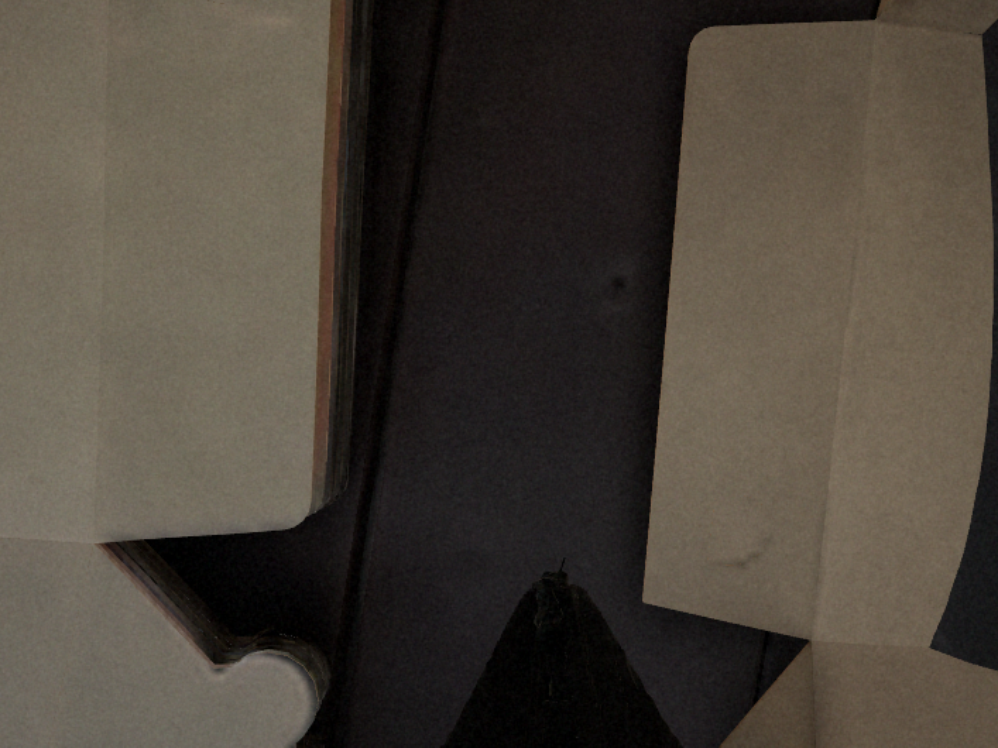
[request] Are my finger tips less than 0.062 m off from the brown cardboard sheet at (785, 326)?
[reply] no
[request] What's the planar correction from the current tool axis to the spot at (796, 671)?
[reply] 0.050 m right and 0.060 m down
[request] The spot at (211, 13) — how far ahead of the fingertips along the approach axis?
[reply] 0.082 m
